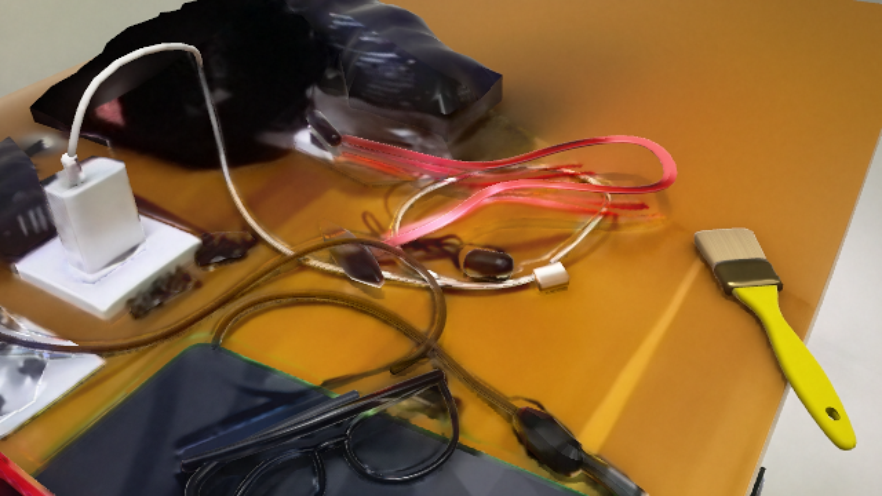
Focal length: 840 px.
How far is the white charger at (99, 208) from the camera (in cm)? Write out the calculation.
Actual size ~ 5.2 cm
Opposite edges: (55, 223), (133, 197)
Size in pixels = sqrt((133 - 55)**2 + (223 - 197)**2) = 82 px
Distance = focal length * actual size / size in pixels = 840 * 5.2 / 82 = 53.3 cm
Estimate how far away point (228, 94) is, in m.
0.758
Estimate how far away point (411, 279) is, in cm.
57.8
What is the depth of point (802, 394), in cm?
47.0
